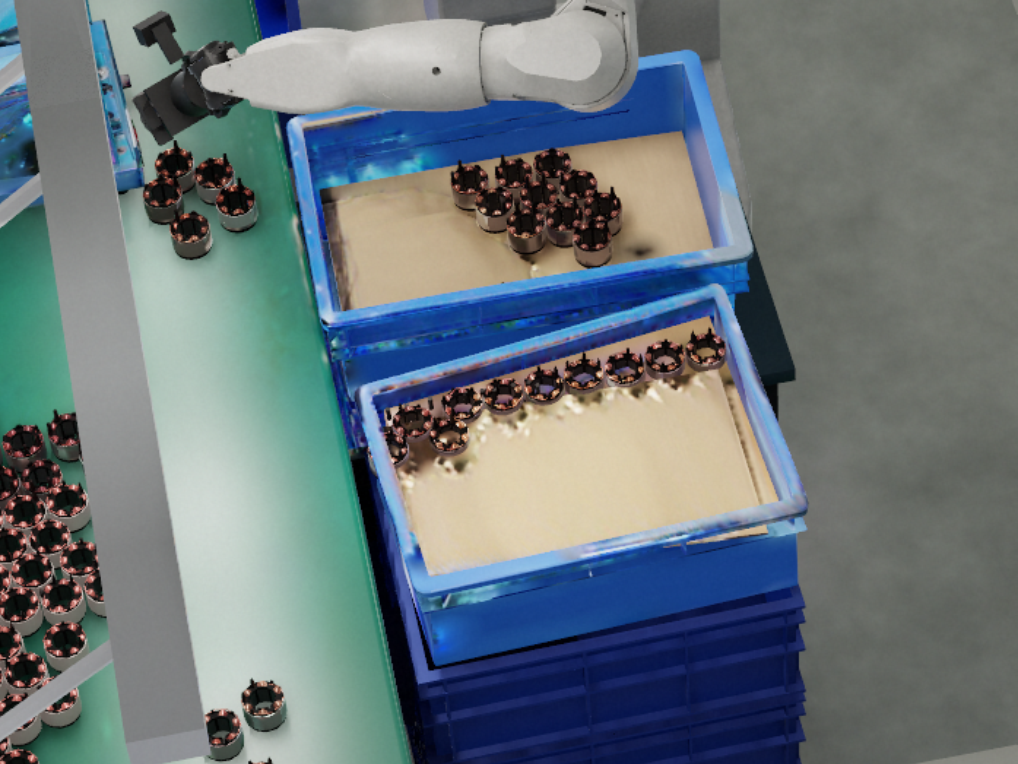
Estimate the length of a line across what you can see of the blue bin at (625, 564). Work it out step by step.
Physical size ≈ 47.0 cm
Edges: (394, 538), (779, 427)
Size in the image = √((779 - 394)² + (538 - 427)²) = 401 px
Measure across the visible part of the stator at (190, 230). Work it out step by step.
Physical size ≈ 5.8 cm
Edges: (190, 213), (190, 259)
Size in the image = 259 - 213 = 46 px
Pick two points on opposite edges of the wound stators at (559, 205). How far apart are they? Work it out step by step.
Physical size ≈ 22.8 cm
Edges: (449, 183), (623, 218)
Size in the image = √((623 - 449)² + (218 - 183)²) = 177 px
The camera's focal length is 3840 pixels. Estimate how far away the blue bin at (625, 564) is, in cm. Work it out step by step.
Depth = focal length · physical size / size in the image = 3840 · 47.0 / 401 = 450.1 cm
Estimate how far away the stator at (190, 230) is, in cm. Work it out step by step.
Depth = focal length · physical size / size in the image = 3840 · 5.8 / 46 = 484.2 cm
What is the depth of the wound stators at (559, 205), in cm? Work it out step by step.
Depth = focal length · physical size / size in the image = 3840 · 22.8 / 177 = 494.6 cm
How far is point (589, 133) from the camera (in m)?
4.912
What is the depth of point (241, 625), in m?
4.377
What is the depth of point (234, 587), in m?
4.410
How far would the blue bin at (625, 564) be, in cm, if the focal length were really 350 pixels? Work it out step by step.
Depth = focal length · physical size / size in the image = 350 · 47.0 / 401 = 41.0 cm
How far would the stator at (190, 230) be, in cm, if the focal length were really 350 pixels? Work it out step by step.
Depth = focal length · physical size / size in the image = 350 · 5.8 / 46 = 44.1 cm
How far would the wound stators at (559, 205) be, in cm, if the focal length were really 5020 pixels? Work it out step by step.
Depth = focal length · physical size / size in the image = 5020 · 22.8 / 177 = 646.6 cm
